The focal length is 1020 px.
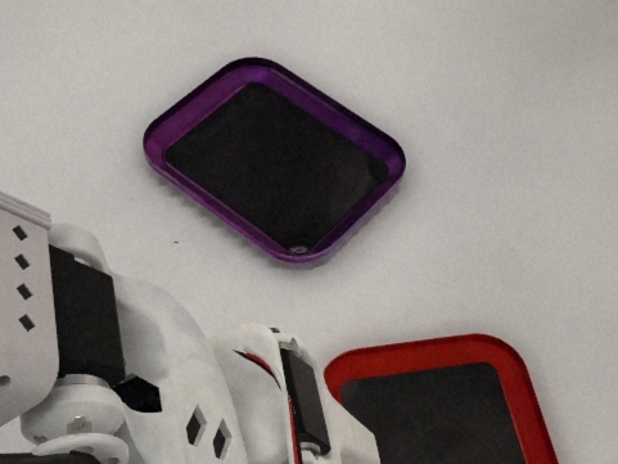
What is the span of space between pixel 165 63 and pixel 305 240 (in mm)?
129

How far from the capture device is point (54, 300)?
9.45 inches

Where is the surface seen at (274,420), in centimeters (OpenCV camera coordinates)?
(-1.0, 5.5, 29.4)

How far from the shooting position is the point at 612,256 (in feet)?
1.53

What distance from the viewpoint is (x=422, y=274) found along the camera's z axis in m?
0.45

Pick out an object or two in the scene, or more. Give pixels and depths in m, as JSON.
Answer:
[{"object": "purple dish", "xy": [279, 138], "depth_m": 0.491}]

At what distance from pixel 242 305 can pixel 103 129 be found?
11.9cm

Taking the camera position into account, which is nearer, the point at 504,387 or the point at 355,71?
the point at 504,387

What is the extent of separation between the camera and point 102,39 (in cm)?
52.4

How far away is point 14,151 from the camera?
479 millimetres

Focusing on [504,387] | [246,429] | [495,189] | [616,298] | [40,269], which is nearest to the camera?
[40,269]

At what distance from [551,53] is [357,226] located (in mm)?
159

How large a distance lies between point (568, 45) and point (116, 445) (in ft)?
1.28

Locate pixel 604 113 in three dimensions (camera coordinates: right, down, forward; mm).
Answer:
(150, -60, 518)

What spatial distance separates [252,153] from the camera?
0.48 m

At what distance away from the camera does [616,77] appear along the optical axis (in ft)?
1.75

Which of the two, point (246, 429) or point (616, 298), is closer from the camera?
point (246, 429)

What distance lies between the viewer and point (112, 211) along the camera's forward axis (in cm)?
46.2
